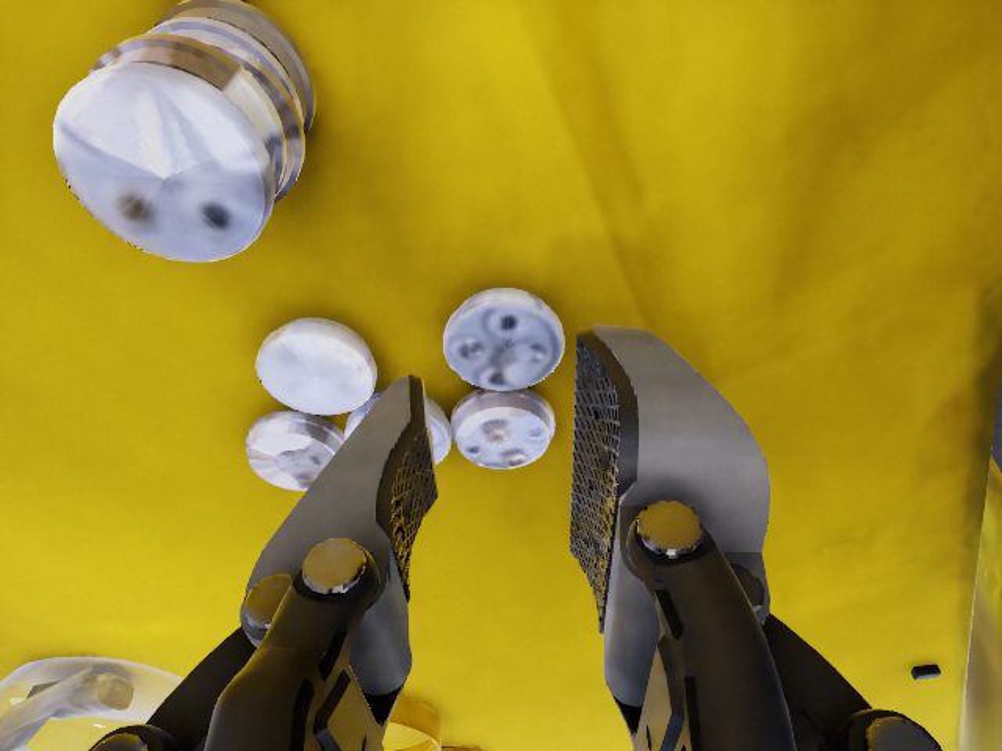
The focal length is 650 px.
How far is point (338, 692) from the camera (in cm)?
7.5
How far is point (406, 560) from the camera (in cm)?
11.1
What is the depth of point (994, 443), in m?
1.386
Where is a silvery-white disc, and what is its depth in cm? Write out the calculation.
Pixel: (514, 326)
Opposite edges: (443, 339), (563, 339)
Apparent size = 563 − 443 = 120 px
Real size ≈ 2.5 cm
Distance = focal length × real size ÷ apparent size = 650 × 2.5 ÷ 120 = 13.5 cm
